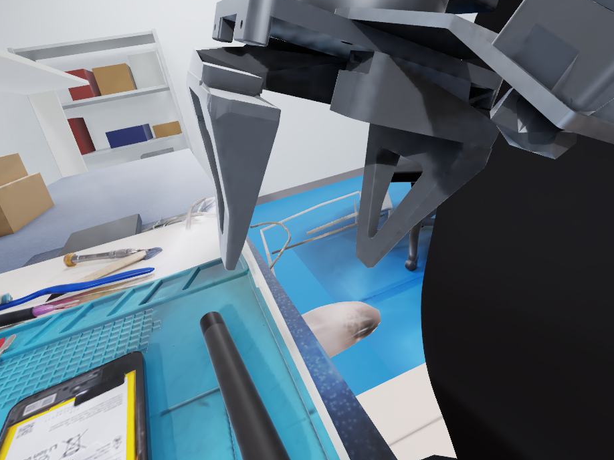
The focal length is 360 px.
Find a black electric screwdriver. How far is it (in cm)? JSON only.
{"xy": [263, 438], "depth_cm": 15.3}
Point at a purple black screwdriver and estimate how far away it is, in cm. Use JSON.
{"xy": [35, 311], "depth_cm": 34.2}
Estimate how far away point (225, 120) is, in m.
0.100
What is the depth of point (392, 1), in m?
0.112
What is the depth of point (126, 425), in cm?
18.4
